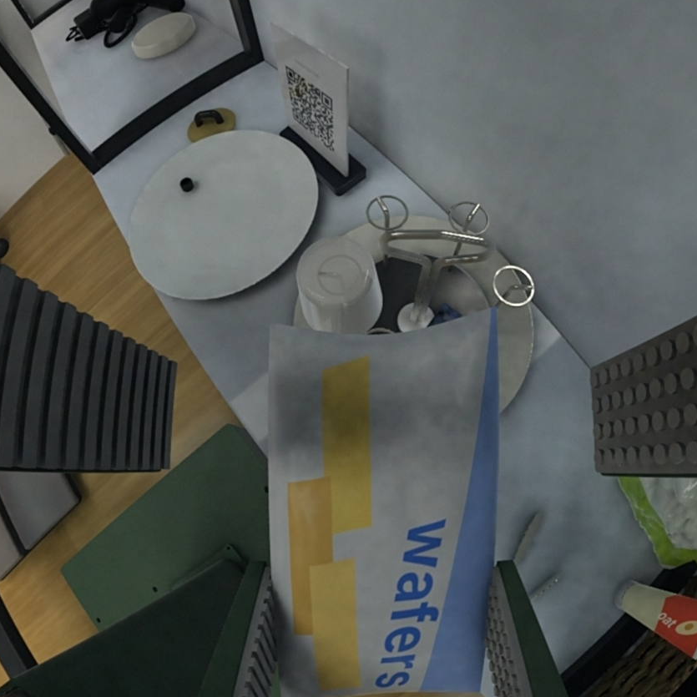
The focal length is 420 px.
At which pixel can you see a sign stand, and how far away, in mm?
(315,113), 475 mm

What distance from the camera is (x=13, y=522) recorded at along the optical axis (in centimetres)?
96.4

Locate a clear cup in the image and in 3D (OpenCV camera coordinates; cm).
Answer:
(331, 286), at (-1.4, -5.1, 34.5)

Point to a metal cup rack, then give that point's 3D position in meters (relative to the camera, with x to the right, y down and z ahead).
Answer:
[416, 305], at (0.067, -0.042, 0.412)

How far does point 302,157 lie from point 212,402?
75.7cm

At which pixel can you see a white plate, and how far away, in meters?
[194, 246], 0.535 meters

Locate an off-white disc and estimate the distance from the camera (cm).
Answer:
[160, 30], 66.1 cm

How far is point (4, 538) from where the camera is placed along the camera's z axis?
95.2 centimetres

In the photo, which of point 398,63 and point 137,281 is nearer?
point 398,63

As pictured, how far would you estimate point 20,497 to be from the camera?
0.984 meters

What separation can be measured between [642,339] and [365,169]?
40.3 centimetres

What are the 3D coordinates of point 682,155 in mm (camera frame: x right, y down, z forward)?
(217, -131, 195)

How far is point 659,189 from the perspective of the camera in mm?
231

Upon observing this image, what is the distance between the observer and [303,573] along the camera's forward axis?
0.314 ft

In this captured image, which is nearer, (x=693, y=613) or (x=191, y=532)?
(x=693, y=613)

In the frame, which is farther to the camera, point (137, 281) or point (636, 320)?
point (137, 281)

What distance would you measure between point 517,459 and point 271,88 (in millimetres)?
681

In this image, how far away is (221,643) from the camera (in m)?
0.080

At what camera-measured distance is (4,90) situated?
977mm

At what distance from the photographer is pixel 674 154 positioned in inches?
7.85

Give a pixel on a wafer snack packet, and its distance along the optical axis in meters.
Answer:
(408, 542), 0.095 meters

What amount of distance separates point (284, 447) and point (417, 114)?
0.447 meters

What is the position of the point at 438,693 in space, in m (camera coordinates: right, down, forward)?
(0.228, 0.938, 0.853)
